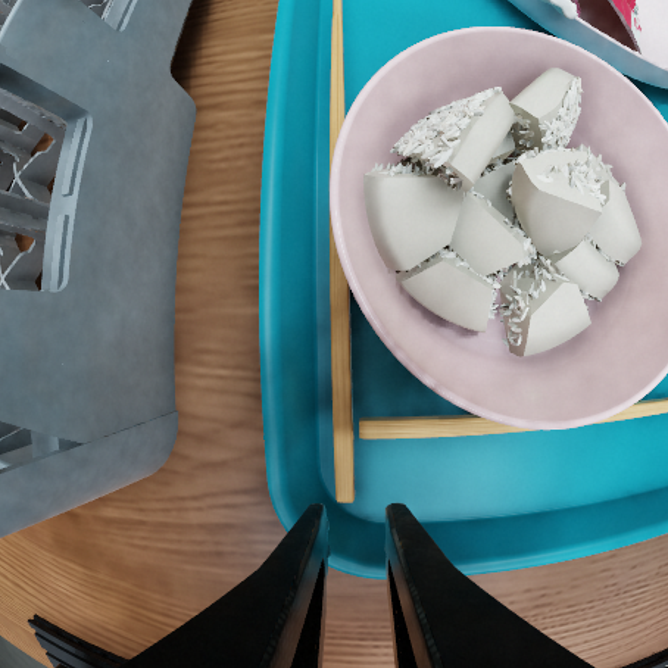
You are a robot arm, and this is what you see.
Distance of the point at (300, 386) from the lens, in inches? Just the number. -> 5.1
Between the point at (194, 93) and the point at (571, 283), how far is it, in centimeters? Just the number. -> 17.6
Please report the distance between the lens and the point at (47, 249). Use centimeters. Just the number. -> 9.2
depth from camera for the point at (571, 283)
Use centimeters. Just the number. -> 10.0
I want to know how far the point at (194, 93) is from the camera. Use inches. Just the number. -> 5.7
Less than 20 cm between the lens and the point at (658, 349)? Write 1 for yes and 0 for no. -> 1
